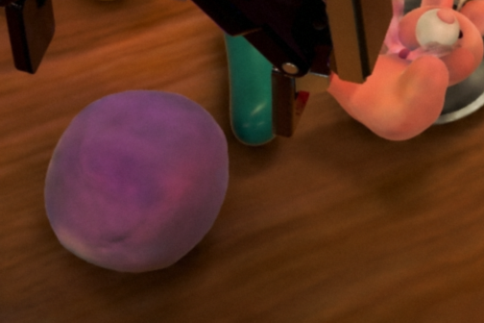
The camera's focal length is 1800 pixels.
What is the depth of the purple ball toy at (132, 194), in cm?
63.2
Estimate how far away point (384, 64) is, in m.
0.671
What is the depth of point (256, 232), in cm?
66.8
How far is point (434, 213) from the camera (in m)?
0.675
